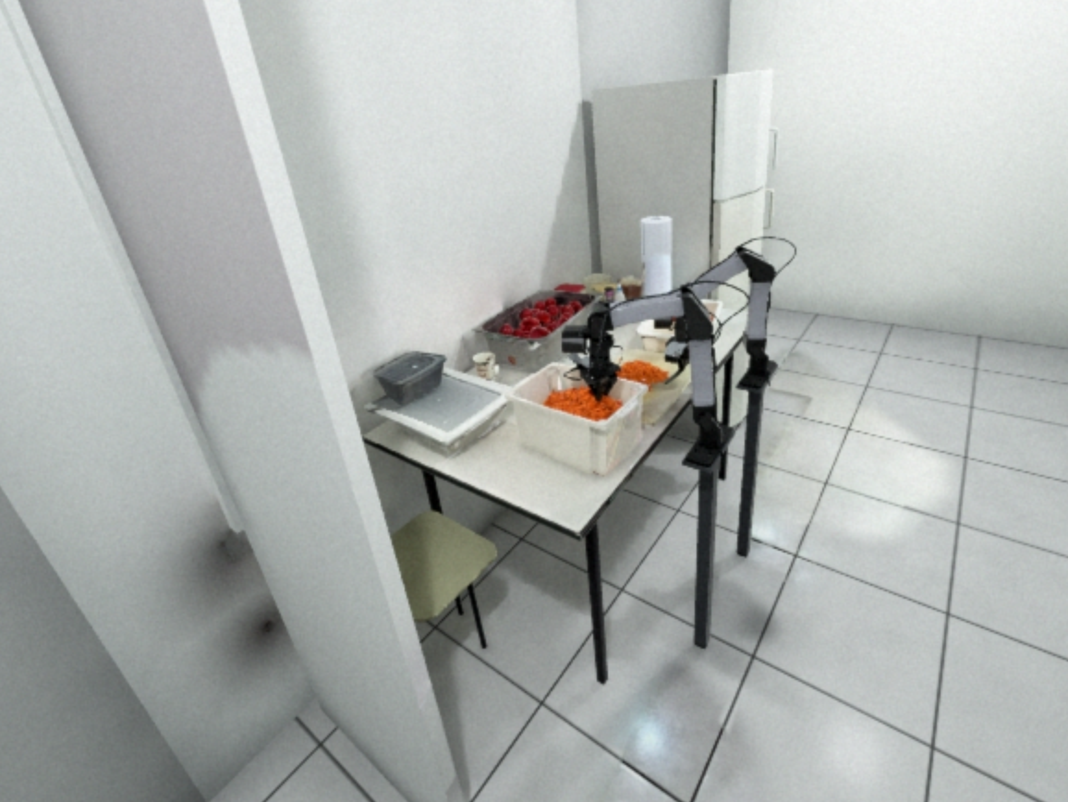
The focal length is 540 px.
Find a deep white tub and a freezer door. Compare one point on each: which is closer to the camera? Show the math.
Deep white tub: pixel (544, 429), depth ≈ 153.0 cm
Freezer door: pixel (741, 104), depth ≈ 220.7 cm
Comparison: 153.0 < 220.7
Closer to the camera: deep white tub
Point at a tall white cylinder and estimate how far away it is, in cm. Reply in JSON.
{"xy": [655, 230], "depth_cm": 227.6}
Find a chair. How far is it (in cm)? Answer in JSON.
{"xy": [438, 577], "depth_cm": 167.4}
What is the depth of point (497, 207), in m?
2.17
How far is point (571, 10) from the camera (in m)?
2.33
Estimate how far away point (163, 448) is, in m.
1.32
